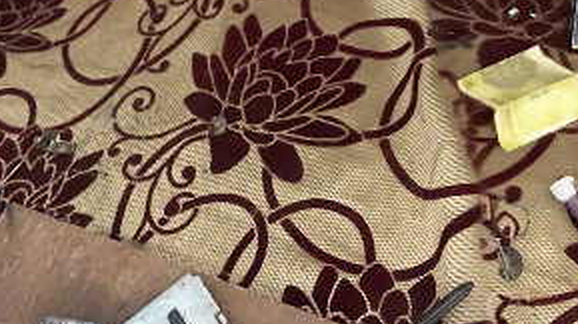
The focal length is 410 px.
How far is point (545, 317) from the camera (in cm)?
24.9
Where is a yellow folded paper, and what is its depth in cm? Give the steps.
Pixel: (533, 95)
Edges: (510, 56), (546, 133)
Apparent span = √((546 − 510)² + (133 − 56)²) = 85 px
Real span ≈ 6.4 cm
Depth = focal length × real span / apparent span = 410 × 6.4 / 85 = 30.9 cm
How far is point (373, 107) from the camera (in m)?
0.323
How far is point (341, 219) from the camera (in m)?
0.295
